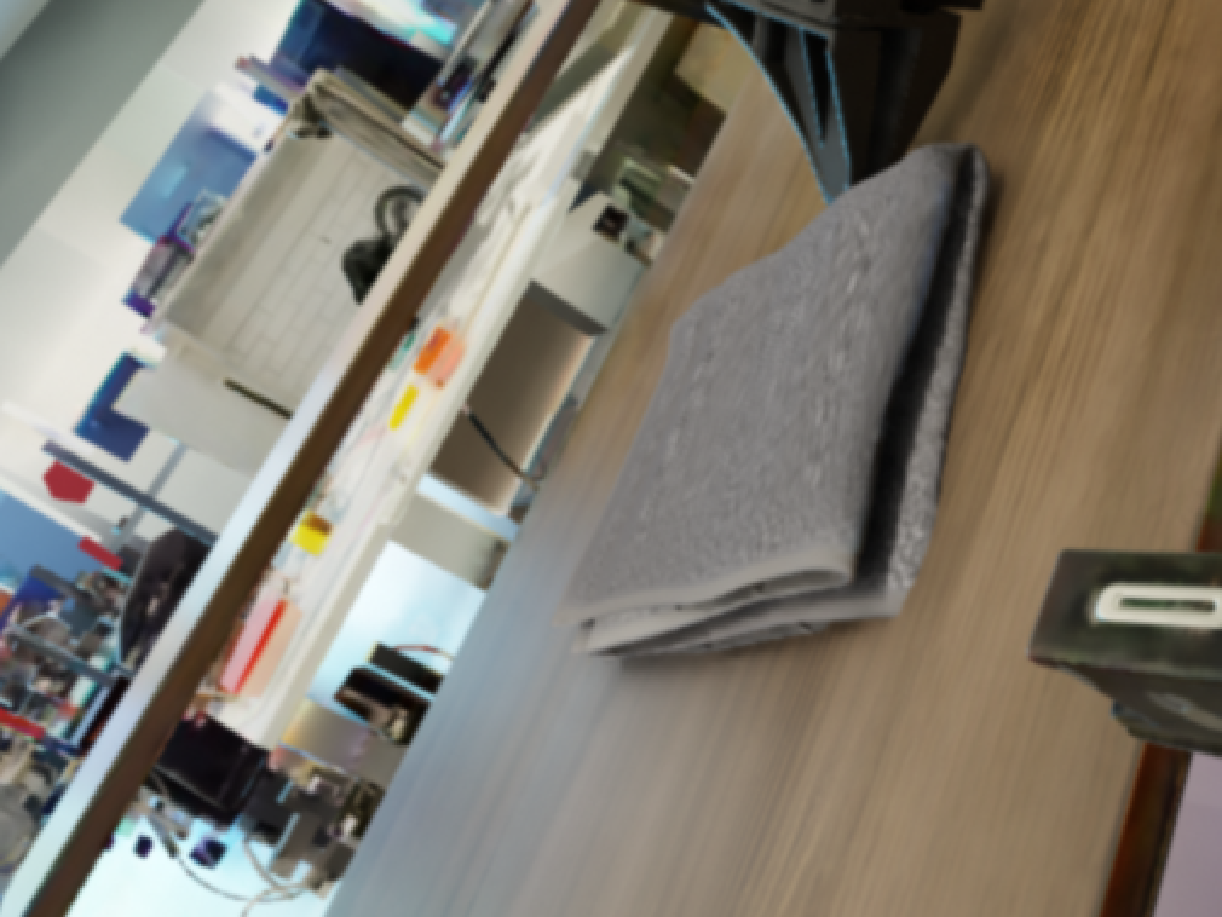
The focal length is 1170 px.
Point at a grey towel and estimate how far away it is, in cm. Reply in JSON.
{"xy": [802, 516], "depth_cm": 33.9}
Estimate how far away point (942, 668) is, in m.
0.296
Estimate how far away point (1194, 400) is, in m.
0.274
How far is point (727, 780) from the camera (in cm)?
34.8
